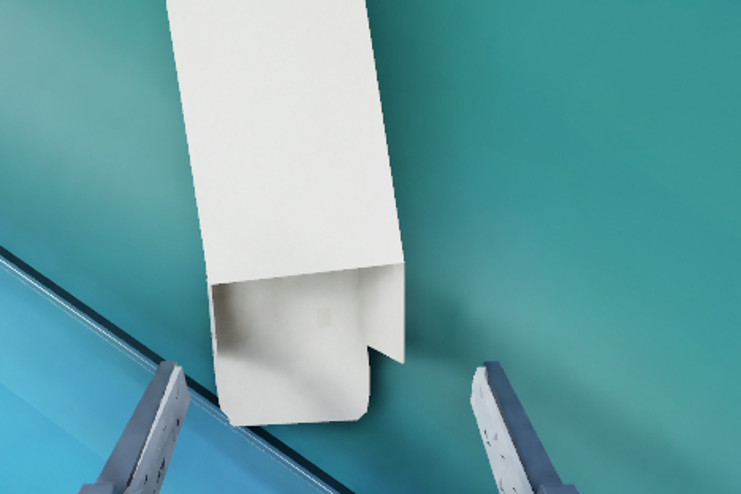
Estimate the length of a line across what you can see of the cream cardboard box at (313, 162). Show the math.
Physical size ≈ 6.6 cm
Edge pixels: (193, 179), (387, 153)
Size in the image = sqrt((387 - 193)^2 + (179 - 153)^2) = 196 px
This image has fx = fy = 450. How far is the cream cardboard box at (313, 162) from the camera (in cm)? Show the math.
Depth = focal length * physical size / size in the image = 450 * 6.6 / 196 = 15.2 cm
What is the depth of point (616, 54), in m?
0.176
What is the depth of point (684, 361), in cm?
17.4
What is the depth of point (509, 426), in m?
0.114
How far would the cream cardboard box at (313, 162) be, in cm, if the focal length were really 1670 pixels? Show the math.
Depth = focal length * physical size / size in the image = 1670 * 6.6 / 196 = 56.2 cm
